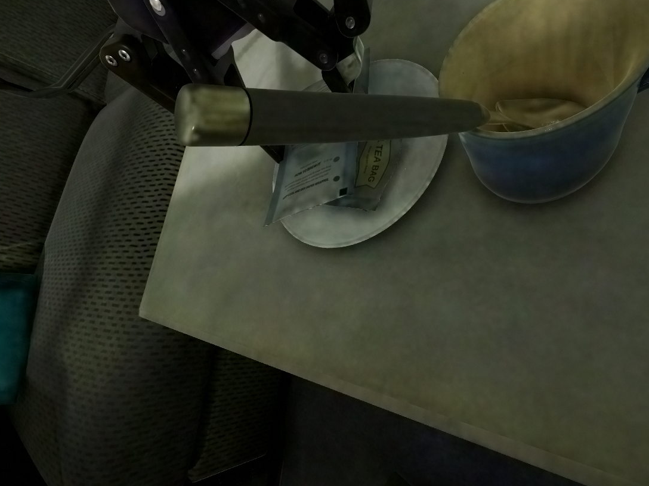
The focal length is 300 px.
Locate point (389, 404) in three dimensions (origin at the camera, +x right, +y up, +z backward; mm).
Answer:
(37, -90, -159)

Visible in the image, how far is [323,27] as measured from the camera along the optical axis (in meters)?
0.141

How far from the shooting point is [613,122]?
9.6 cm

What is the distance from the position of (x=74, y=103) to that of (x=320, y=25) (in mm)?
913

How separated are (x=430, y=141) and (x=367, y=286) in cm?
9.6

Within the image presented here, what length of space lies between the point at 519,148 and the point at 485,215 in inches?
2.48

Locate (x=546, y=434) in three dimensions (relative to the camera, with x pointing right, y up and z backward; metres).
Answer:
(0.094, -0.081, -0.118)

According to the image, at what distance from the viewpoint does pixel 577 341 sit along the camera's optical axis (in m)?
0.121

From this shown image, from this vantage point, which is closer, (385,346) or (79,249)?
(385,346)

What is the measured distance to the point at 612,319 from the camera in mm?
117

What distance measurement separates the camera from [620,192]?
0.127m

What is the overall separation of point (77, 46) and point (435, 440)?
1.224m

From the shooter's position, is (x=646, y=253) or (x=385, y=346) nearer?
(x=646, y=253)

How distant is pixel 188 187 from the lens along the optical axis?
37.2cm

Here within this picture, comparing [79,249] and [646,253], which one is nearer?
[646,253]

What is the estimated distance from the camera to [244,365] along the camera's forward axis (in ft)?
1.923

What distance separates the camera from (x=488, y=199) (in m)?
0.160
